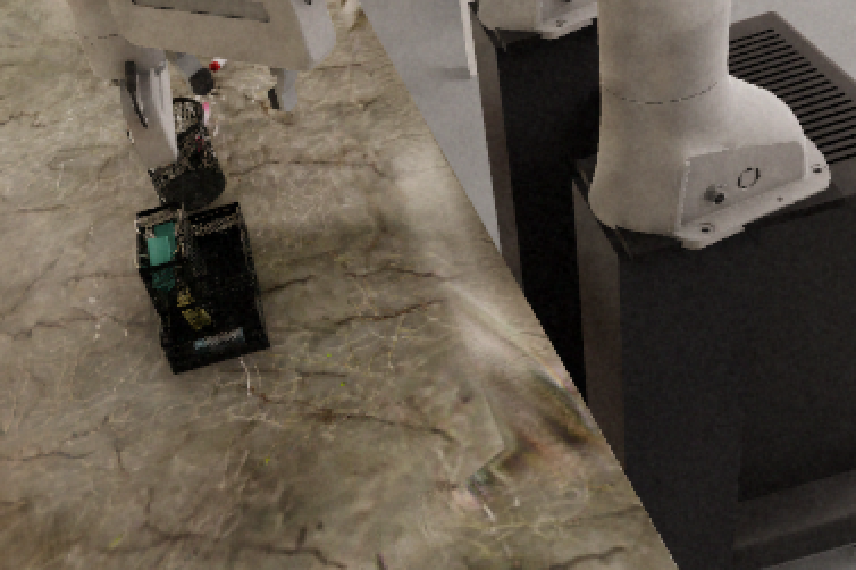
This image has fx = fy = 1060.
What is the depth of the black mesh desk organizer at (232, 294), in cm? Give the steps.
True size ≈ 11.1 cm
Edges: (149, 295), (254, 265)
Size in the image = √((254 - 149)² + (295 - 265)²) = 109 px
Distance from the camera = focal length · true size / size in the image = 1060 · 11.1 / 109 = 107.9 cm
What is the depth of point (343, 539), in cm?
87.0
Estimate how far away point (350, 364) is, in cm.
100.9
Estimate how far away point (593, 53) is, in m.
1.370
